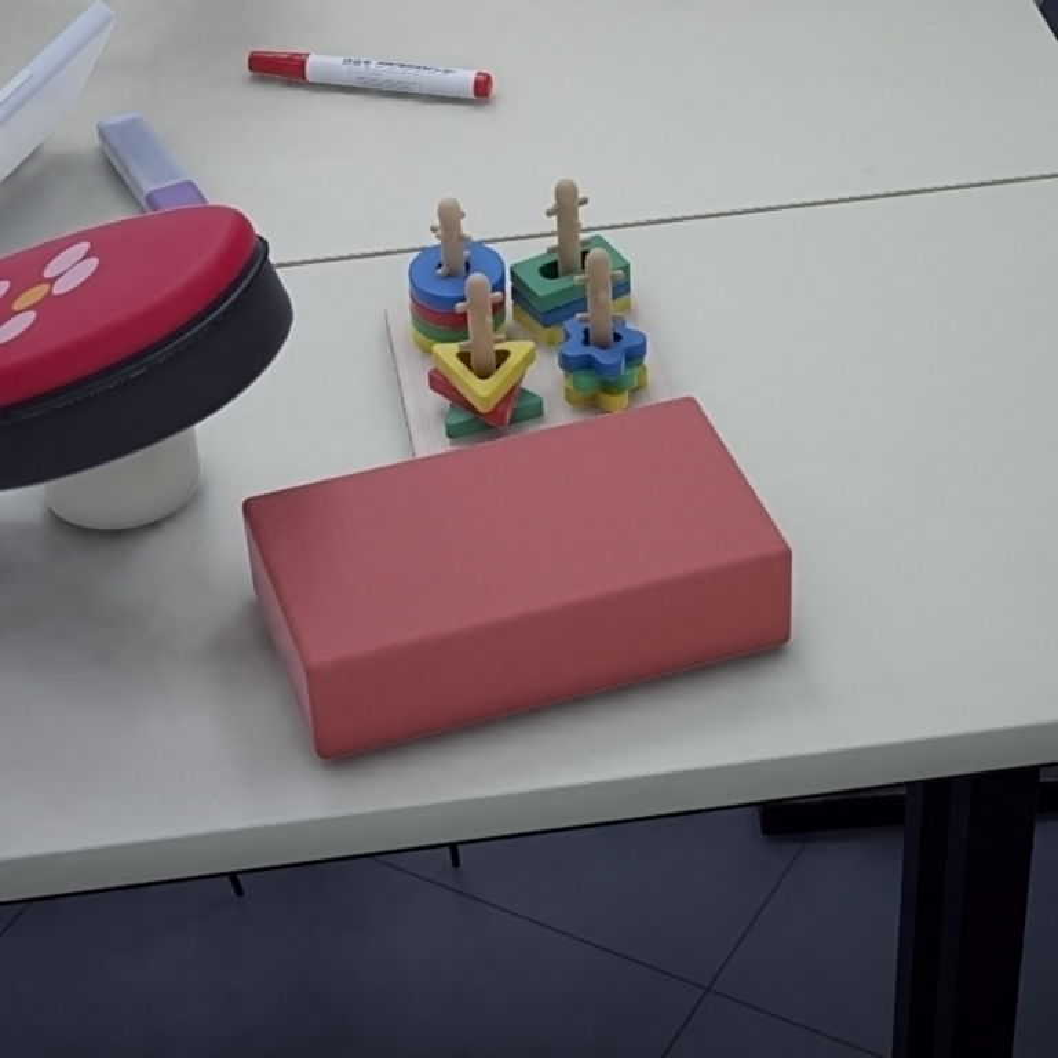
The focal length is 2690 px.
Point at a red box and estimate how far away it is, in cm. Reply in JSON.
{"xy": [511, 539], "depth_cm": 107.5}
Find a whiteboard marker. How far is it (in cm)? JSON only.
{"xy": [350, 72], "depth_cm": 145.6}
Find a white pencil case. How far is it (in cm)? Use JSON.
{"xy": [28, 98], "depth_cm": 130.4}
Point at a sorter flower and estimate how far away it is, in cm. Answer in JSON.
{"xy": [626, 380], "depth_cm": 119.8}
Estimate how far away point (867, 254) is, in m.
1.31
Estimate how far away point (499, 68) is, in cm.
147.5
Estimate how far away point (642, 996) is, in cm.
195.9
